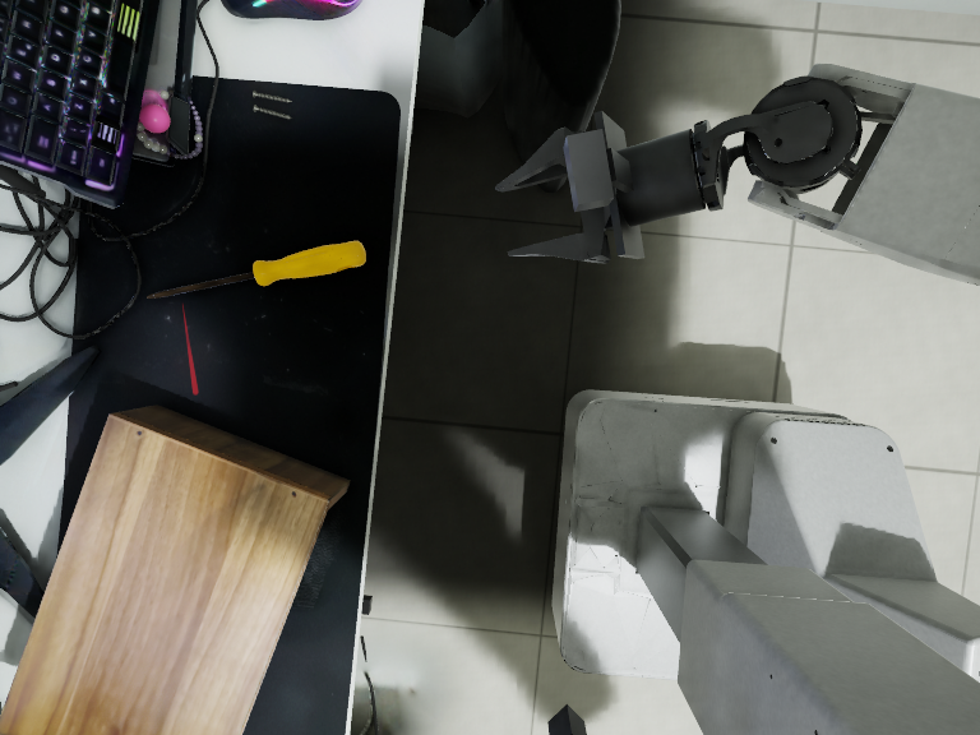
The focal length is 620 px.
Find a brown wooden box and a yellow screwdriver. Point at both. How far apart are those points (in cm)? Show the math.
Brown wooden box: at (143, 545), depth ≈ 54.7 cm
Yellow screwdriver: at (328, 254), depth ≈ 58.4 cm
Gap in the image plane ≈ 30.4 cm
Depth gap = 58.4 − 54.7 = 3.7 cm
Distance = √(gap in the image plane² + depth gap²) = √(30.4² + 3.7²) = 30.6 cm
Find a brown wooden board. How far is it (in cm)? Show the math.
Pixel: (234, 451)
Edges: (129, 409), (343, 495)
Apparent size = √((343 − 129)² + (495 − 409)²) = 231 px
Real size ≈ 21.1 cm
Distance = focal length × real size / apparent size = 620 × 21.1 / 231 = 56.6 cm
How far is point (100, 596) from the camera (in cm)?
55.0
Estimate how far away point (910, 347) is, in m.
1.332
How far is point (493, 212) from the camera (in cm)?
134.0
